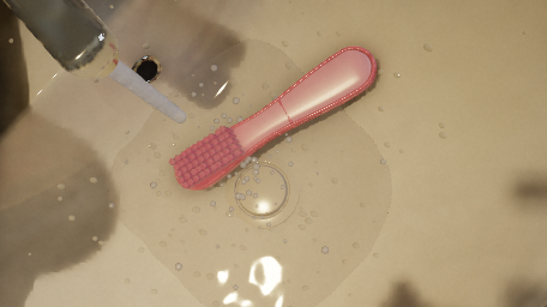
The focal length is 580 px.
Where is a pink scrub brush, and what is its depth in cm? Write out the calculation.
Position in the image: (257, 130)
Endpoints: (178, 181), (374, 56)
Span in pixels = sqrt((374 - 178)^2 + (181 - 56)^2) = 232 px
Physical span ≈ 16.9 cm
Distance = focal length * physical span / span in pixels = 580 * 16.9 / 232 = 42.2 cm
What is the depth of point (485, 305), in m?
0.35
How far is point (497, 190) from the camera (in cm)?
38.5
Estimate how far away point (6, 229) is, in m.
0.43
